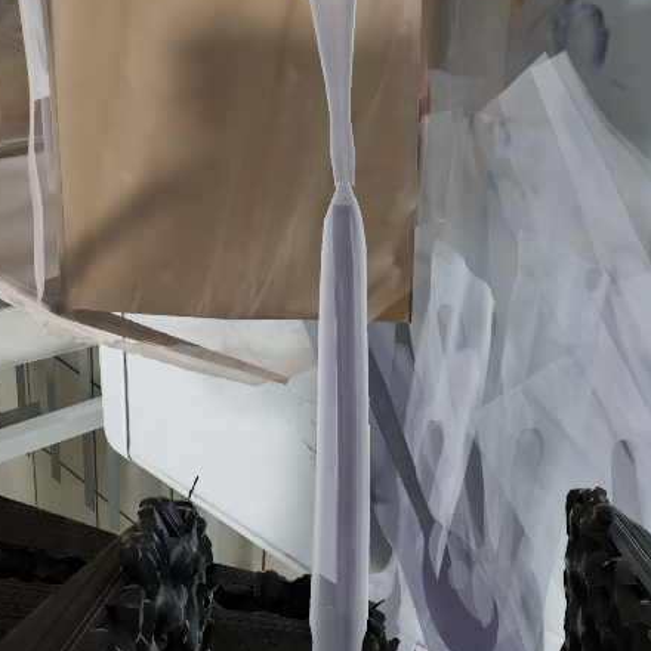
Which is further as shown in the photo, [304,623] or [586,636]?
[304,623]

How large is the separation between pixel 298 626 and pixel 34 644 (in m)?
0.080

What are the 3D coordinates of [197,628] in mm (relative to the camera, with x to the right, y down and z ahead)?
(-12, 29, 96)

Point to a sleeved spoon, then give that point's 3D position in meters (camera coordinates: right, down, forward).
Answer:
(469, 312), at (0.049, -0.004, 0.341)

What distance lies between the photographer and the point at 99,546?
15.5 centimetres

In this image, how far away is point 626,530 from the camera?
0.284 ft

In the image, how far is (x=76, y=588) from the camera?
0.077m

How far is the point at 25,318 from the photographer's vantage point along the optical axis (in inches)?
22.20

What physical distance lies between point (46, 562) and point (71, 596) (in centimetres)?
8.1

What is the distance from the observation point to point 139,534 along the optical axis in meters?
0.081

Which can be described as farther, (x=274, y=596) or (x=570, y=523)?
(x=274, y=596)

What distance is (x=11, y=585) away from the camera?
5.49 inches

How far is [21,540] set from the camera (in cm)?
15.2

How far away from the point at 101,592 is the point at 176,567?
0.043ft

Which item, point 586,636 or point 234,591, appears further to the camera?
point 234,591

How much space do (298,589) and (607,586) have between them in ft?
0.257

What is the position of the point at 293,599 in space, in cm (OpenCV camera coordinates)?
(-0.5, 4.2, 15.2)

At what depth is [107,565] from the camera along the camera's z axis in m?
0.082
